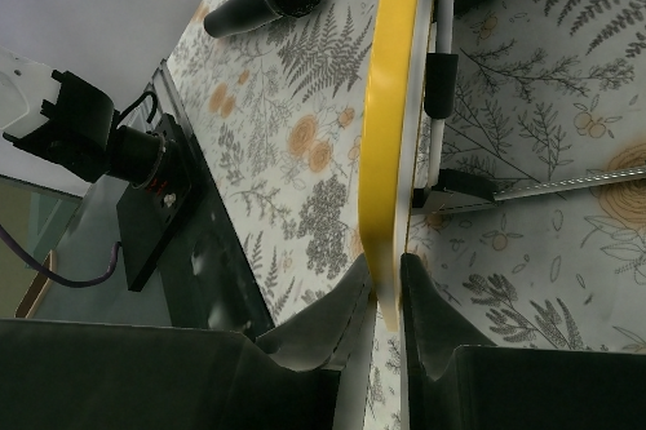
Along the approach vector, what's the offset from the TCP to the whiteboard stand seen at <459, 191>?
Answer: ~84 mm
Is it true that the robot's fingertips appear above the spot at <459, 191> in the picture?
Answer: No
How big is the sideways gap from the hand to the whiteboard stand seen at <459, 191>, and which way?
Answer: Right: 32 mm
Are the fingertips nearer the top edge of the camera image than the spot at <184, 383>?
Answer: Yes
